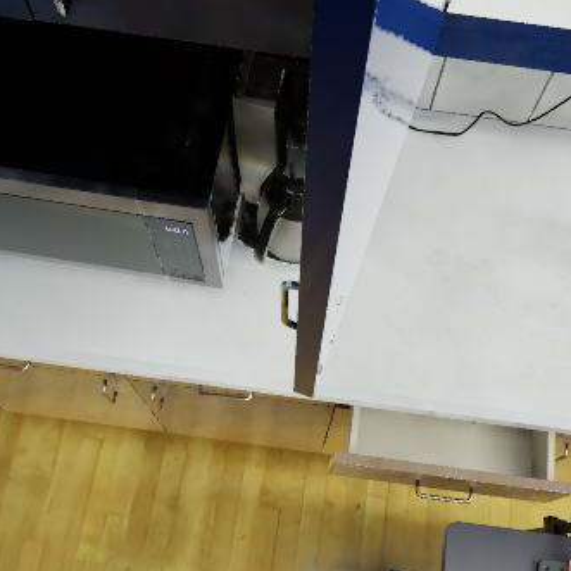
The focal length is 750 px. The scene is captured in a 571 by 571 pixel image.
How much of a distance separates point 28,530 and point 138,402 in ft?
2.000

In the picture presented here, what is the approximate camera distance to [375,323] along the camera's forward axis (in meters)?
1.364

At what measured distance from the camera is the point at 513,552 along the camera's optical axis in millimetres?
1195

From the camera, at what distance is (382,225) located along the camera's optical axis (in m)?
1.439

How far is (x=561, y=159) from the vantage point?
149.7 centimetres

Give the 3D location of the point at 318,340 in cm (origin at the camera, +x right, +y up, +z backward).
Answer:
(2.5, -4.2, -56.4)

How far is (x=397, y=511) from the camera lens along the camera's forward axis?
2059 millimetres

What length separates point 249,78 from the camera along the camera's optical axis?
1127 mm

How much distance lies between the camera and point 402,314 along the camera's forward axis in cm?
137.1

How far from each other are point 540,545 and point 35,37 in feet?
3.741

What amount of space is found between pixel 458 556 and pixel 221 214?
26.49 inches

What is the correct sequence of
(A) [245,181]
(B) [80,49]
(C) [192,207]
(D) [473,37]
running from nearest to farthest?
1. (D) [473,37]
2. (C) [192,207]
3. (B) [80,49]
4. (A) [245,181]

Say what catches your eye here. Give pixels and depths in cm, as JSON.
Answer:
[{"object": "low door", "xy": [73, 387], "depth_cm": 167.5}]

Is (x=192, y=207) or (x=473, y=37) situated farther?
(x=192, y=207)

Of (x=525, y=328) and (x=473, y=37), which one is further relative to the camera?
(x=525, y=328)

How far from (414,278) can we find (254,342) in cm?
32.4

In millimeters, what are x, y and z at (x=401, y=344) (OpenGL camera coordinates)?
(210, -107, -1350)

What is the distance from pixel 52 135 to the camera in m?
1.121
